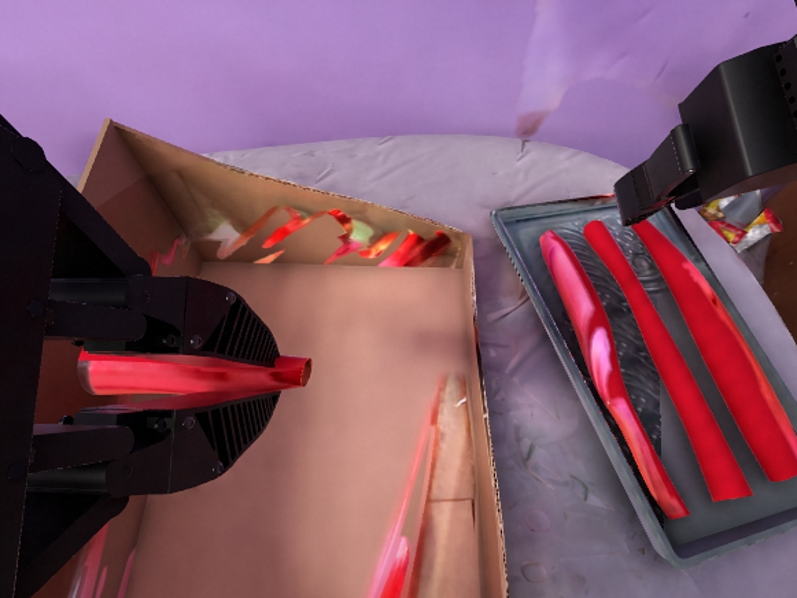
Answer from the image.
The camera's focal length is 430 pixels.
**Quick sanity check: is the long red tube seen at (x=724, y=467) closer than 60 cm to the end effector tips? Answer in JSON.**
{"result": true}

